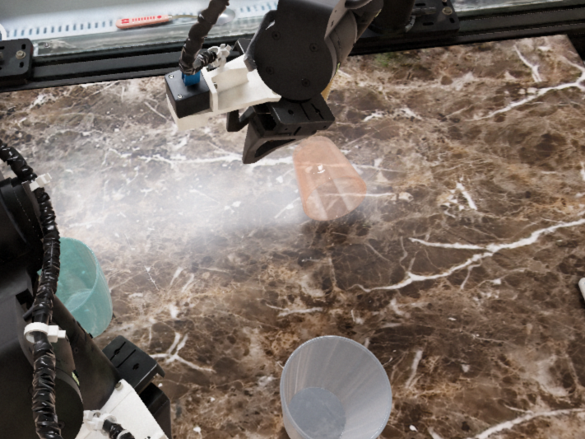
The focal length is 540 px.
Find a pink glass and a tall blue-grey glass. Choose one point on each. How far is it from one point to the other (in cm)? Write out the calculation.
Pink glass: pixel (321, 201), depth ≈ 64.4 cm
Tall blue-grey glass: pixel (350, 402), depth ≈ 50.2 cm
Offset in the image plane ≈ 18.3 cm
Depth offset = 64.4 - 50.2 = 14.2 cm
Distance = sqrt(offset in the image plane^2 + depth offset^2) = sqrt(18.3^2 + 14.2^2) = 23.2 cm
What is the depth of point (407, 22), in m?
0.753
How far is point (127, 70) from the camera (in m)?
0.777
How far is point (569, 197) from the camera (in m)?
0.638
